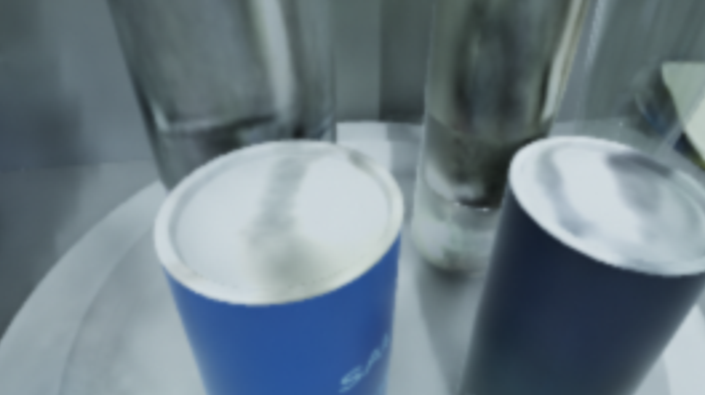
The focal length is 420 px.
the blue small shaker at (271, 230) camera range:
7.5 cm.
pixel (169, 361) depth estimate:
15.7 cm.
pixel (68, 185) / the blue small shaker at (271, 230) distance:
20.2 cm.
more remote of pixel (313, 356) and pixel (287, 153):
Pixel (287, 153).
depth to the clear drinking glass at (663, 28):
16.9 cm.
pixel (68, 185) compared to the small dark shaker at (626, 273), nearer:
The small dark shaker at (626, 273).
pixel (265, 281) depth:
6.7 cm.
